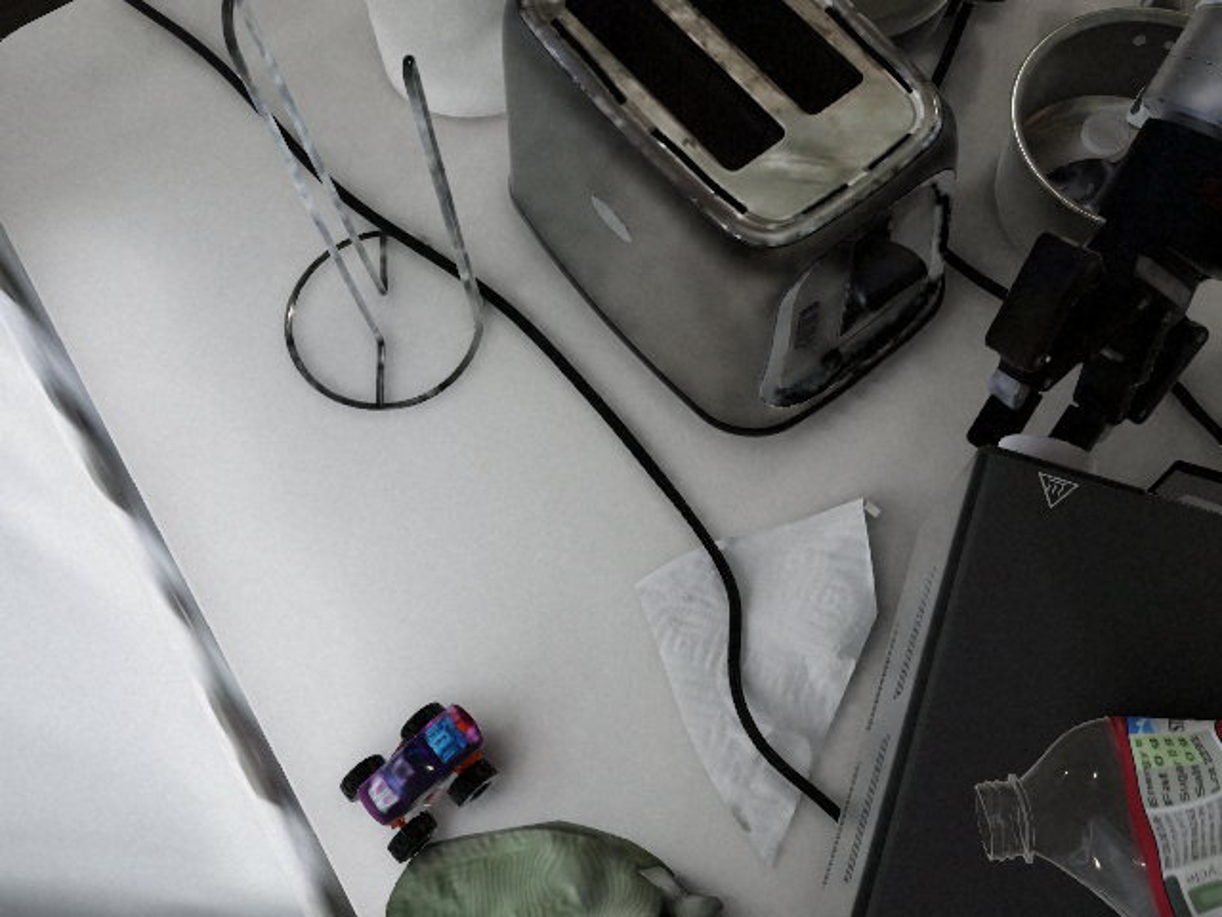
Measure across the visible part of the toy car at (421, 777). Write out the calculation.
Physical size ≈ 6.7 cm
Edge pixels: (374, 819), (479, 727)
Apparent size = sqrt((479 - 374)^2 + (819 - 727)^2) = 140 px
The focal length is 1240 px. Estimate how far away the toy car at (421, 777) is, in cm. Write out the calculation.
Depth = focal length * physical size / apparent size = 1240 * 6.7 / 140 = 59.3 cm
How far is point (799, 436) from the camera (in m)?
0.722
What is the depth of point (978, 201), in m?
0.774
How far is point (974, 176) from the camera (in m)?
0.781
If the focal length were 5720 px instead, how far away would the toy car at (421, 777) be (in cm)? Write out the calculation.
Depth = focal length * physical size / apparent size = 5720 * 6.7 / 140 = 273.7 cm
